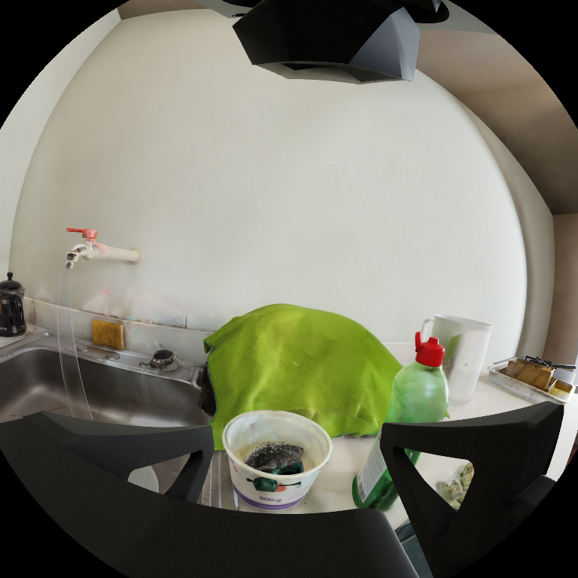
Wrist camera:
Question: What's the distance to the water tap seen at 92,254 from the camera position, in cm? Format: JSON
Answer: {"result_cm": 29}

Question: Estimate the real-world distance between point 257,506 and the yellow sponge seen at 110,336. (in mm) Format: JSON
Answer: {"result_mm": 554}

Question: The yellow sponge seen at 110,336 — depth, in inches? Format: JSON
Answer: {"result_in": 19}

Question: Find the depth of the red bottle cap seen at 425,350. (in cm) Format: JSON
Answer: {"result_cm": 18}

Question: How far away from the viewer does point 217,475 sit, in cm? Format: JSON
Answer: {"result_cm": 21}

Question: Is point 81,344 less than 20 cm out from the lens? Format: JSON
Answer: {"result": false}

